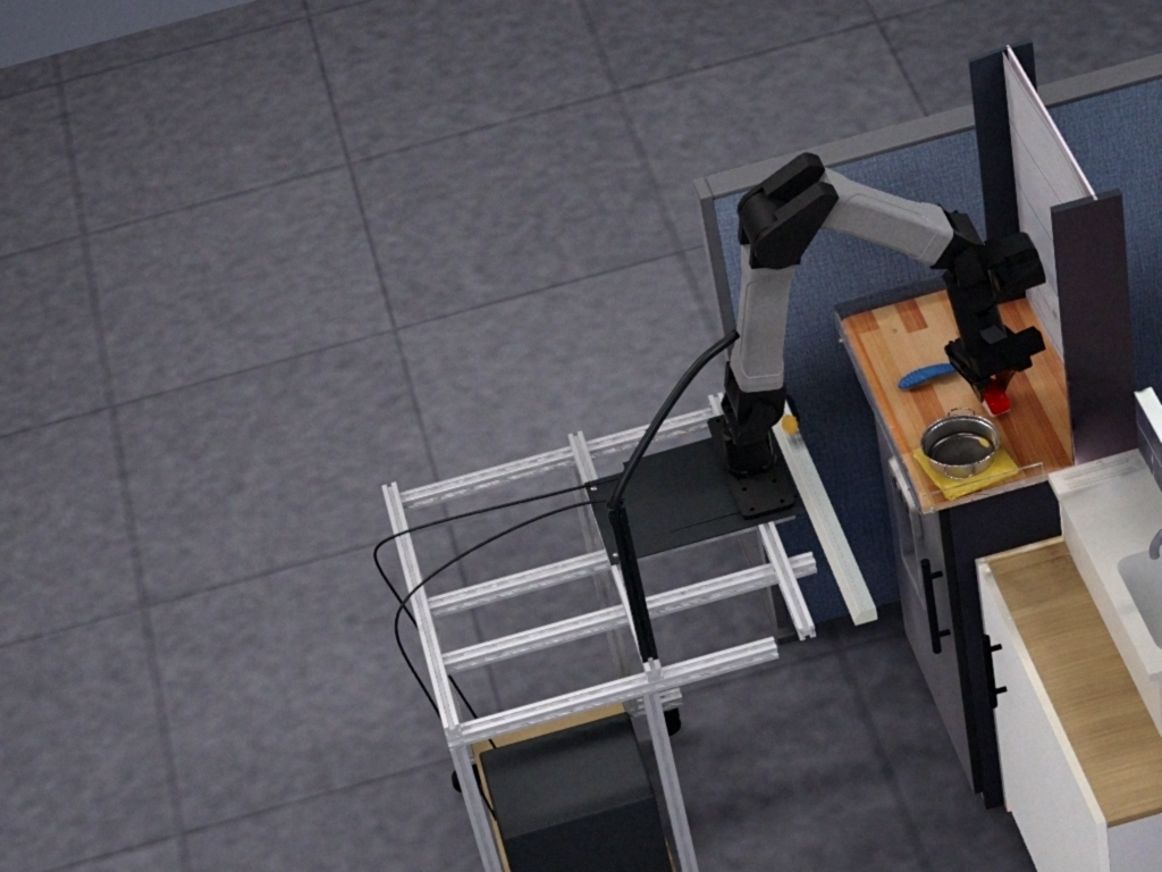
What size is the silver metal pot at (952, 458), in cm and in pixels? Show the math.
Actual size ≈ 9.8 cm
Opposite edges: (934, 471), (986, 419)
Size in pixels = sqrt((986 - 934)^2 + (471 - 419)^2) = 74 px
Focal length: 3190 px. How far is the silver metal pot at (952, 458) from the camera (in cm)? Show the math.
Depth = focal length * actual size / size in pixels = 3190 * 9.8 / 74 = 422.5 cm
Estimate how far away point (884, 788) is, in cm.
448.0
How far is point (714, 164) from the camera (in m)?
5.601
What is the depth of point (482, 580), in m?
4.925
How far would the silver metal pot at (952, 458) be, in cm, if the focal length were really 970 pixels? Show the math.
Depth = focal length * actual size / size in pixels = 970 * 9.8 / 74 = 128.5 cm
